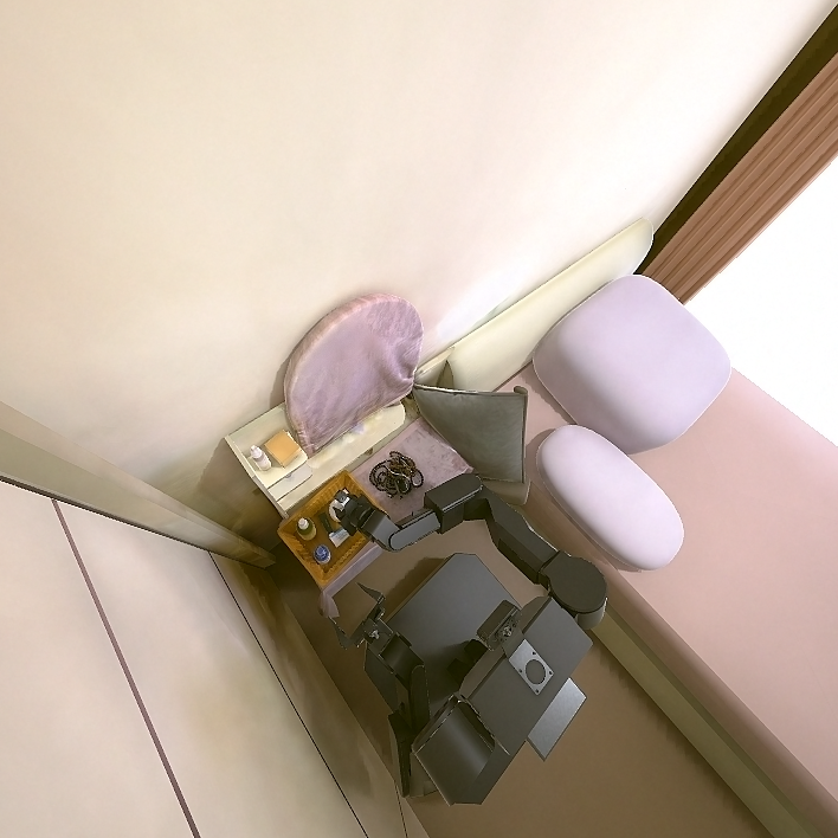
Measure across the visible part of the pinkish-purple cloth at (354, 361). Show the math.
True size ≈ 39.4 cm
Edge pixels: (286, 407), (420, 319)
Size in pixels = √((420 − 286)² + (407 − 319)²) = 160 px
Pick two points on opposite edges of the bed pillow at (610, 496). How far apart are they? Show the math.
True size ≈ 33.8 cm
Edge pixels: (581, 526), (640, 467)
Size in pixels = √((640 − 581)² + (526 − 467)²) = 83 px
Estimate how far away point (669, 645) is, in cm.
142.5
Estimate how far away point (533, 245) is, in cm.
129.0
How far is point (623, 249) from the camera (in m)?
1.837
